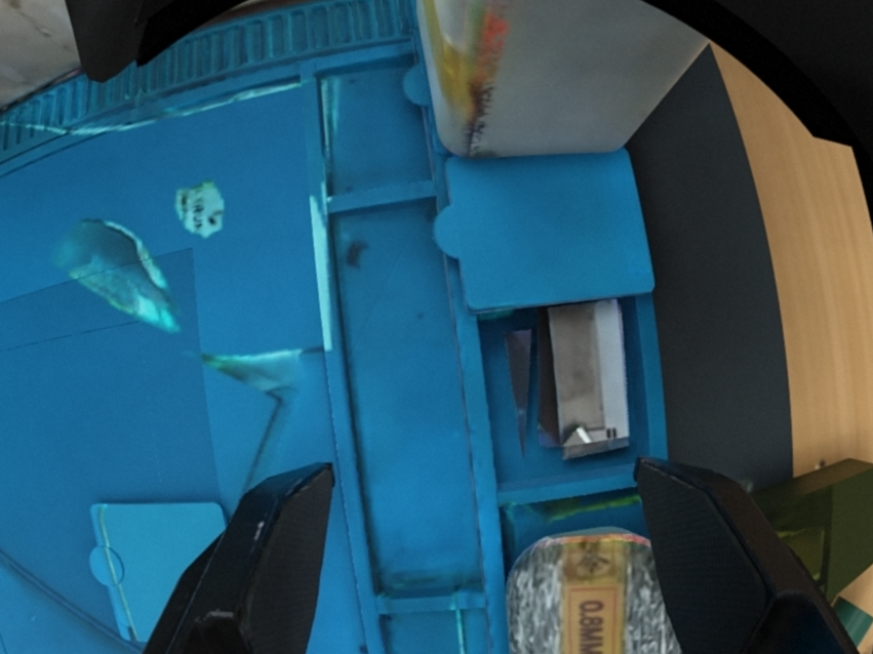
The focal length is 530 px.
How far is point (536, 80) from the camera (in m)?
0.083
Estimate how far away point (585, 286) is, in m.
0.121
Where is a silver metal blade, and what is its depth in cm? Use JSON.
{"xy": [592, 345], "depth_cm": 12.9}
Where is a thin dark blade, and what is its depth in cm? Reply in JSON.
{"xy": [521, 361], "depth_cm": 13.2}
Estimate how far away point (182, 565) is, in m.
0.142
